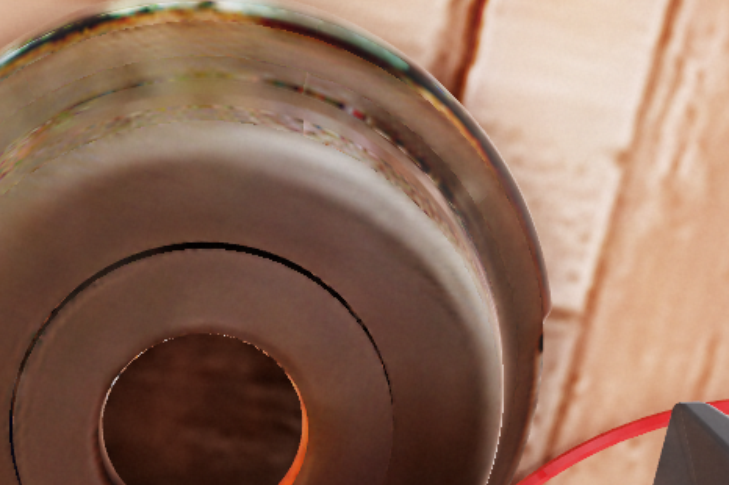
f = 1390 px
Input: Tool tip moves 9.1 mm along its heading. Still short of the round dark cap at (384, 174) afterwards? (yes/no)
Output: Yes
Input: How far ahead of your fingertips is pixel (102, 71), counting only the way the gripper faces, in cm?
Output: ~3.6 cm
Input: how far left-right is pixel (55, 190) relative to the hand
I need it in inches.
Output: 0.6 in to the left
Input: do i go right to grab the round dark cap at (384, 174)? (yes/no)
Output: Yes
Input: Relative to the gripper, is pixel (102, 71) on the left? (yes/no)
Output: Yes
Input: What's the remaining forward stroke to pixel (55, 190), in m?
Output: ~0.019 m
